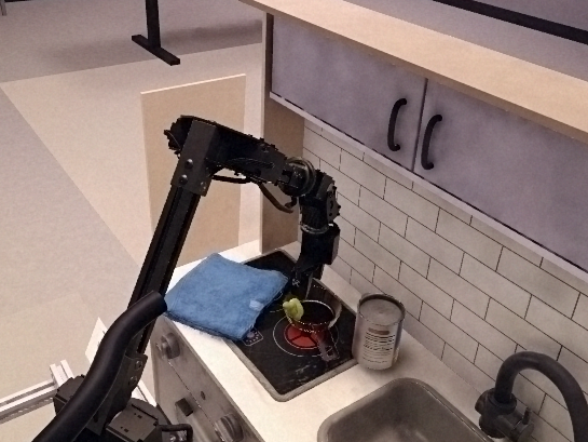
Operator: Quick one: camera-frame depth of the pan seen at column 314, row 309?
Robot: 935 mm
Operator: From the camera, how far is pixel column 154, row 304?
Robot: 293 mm
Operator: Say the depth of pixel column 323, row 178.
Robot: 768 mm
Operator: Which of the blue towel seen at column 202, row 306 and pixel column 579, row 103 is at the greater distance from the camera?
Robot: the blue towel seen at column 202, row 306
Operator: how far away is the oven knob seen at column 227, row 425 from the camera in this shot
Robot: 815 mm
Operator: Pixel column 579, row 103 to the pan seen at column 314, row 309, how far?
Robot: 517 mm
